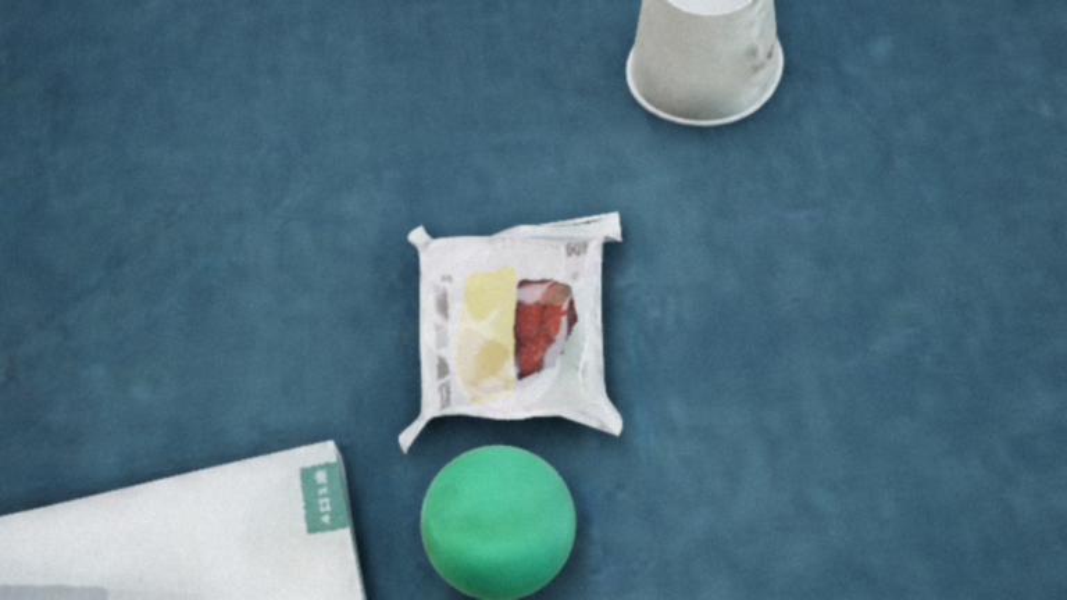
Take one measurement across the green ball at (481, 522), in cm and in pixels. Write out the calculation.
True span ~ 6.1 cm
Edge pixels: (421, 522), (574, 522)
Span in pixels = 574 - 421 = 153 px
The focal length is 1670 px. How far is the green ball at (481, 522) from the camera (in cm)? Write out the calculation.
Depth = focal length * true span / span in pixels = 1670 * 6.1 / 153 = 66.6 cm
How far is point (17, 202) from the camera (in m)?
0.79
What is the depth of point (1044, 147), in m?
0.77
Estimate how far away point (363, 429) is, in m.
0.73
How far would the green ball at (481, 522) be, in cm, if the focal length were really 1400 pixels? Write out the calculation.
Depth = focal length * true span / span in pixels = 1400 * 6.1 / 153 = 55.8 cm
